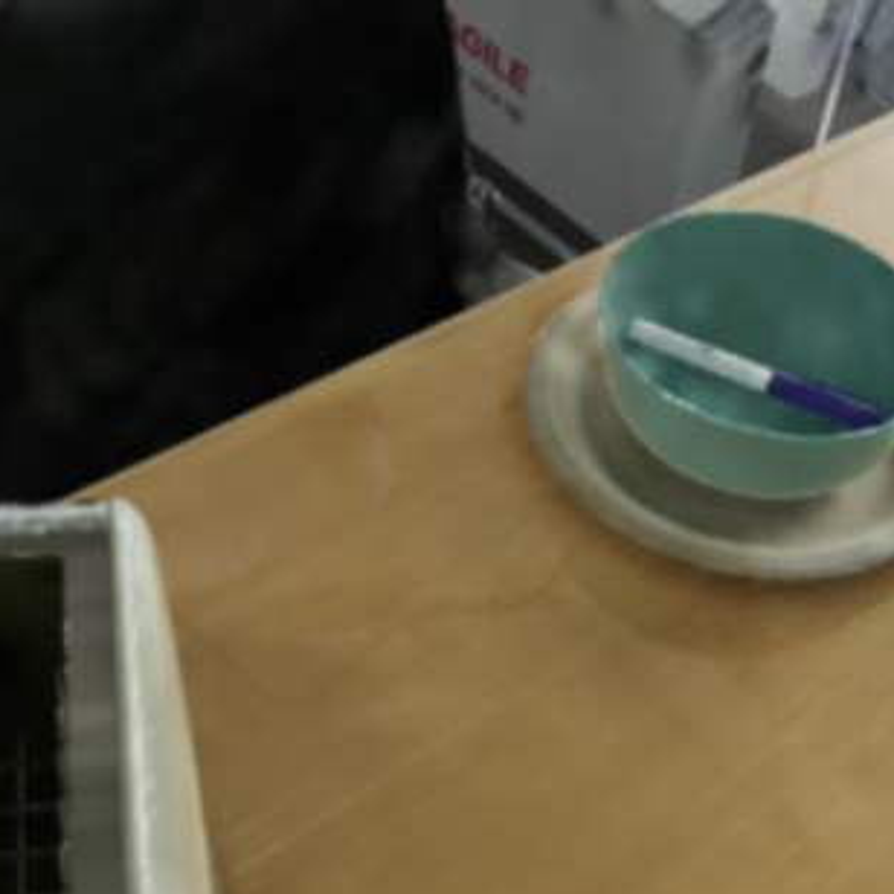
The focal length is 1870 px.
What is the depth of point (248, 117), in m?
0.97
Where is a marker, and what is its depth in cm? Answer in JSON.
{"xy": [680, 349], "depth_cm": 92.5}
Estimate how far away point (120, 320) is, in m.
0.98
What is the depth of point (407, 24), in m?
1.06
